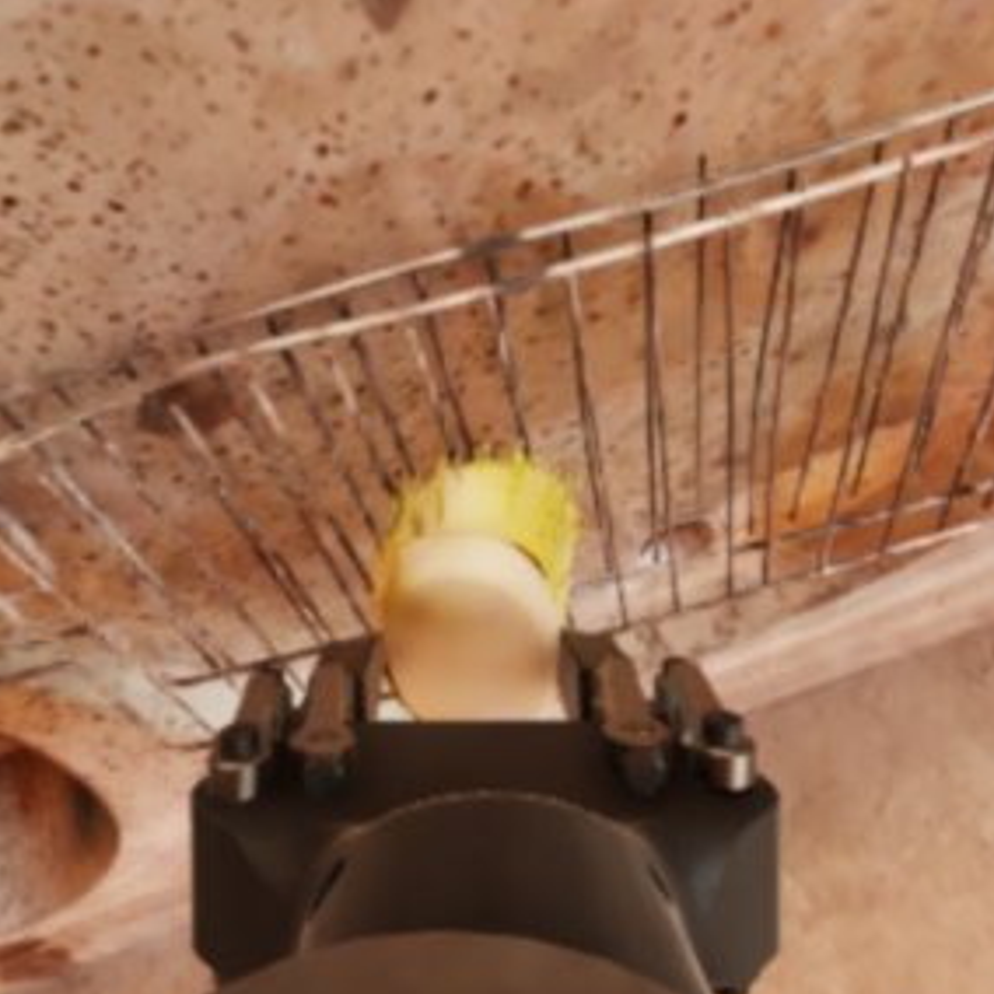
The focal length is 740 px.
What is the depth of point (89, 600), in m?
0.300
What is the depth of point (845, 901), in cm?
33.7
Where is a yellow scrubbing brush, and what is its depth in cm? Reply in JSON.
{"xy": [498, 638], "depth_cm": 19.6}
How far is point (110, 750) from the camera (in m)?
0.340
